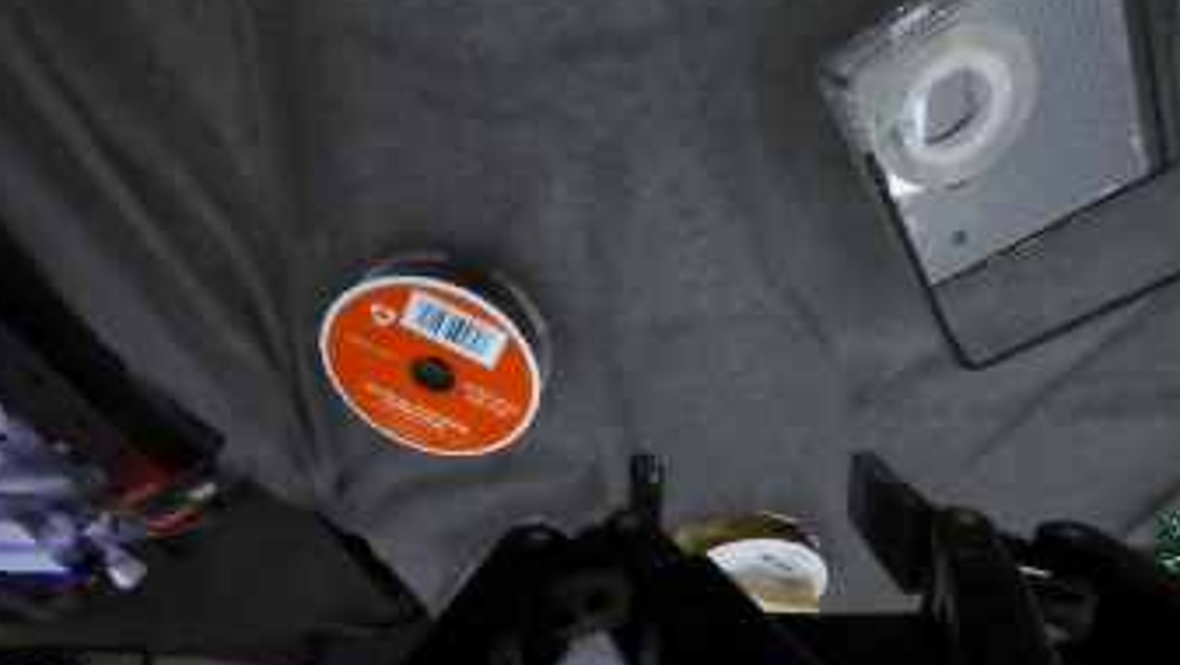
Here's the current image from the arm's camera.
<question>If I'm looking through this camera, how far away is the orange ribbon spool at (379, 365)? Say it as you would aloud.</question>
<answer>Two hundred forty-six millimetres</answer>
<question>will need to grip the orange ribbon spool at (379, 365), how wide is it
Say it as you would aloud.</question>
<answer>Ninety-seven millimetres</answer>
<question>Please determine how far apart the orange ribbon spool at (379, 365) and the small white roll at (996, 106) are. Say it as you would aloud.</question>
<answer>Two hundred sixty-eight millimetres</answer>
